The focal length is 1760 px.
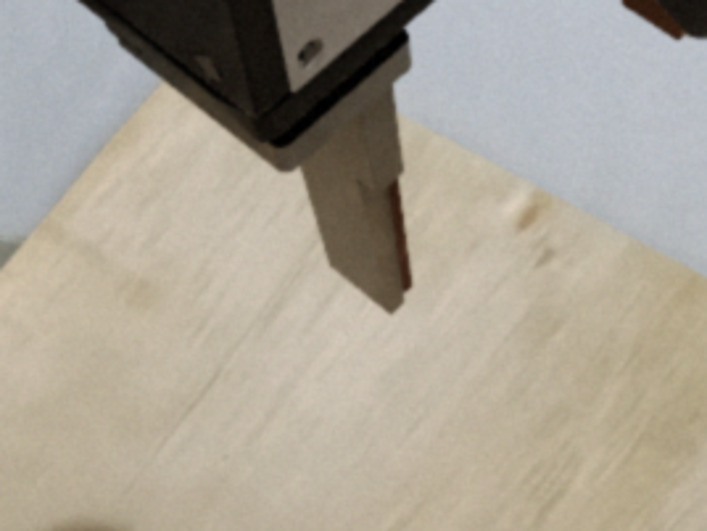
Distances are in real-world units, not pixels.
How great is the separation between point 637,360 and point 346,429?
0.09m

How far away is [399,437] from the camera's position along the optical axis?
0.51m

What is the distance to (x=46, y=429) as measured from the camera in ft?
1.72

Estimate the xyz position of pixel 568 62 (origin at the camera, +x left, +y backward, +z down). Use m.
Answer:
(-0.069, -0.578, -0.066)

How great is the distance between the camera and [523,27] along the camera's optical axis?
23.12 inches

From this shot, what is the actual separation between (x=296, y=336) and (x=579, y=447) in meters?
0.09

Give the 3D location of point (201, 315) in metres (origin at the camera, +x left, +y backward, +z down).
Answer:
(0.046, -0.538, 0.015)

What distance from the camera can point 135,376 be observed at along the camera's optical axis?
1.735 ft

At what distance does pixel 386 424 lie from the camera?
0.51 m

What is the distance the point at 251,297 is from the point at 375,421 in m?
0.06

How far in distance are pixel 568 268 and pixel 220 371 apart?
0.358 feet

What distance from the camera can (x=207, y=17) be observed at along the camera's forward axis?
8.47 inches

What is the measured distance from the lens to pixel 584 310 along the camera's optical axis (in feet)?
1.73

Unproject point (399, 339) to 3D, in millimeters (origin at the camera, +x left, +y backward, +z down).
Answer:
(-14, -527, 22)

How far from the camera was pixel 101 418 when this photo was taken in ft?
1.72

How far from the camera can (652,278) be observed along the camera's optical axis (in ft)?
1.74
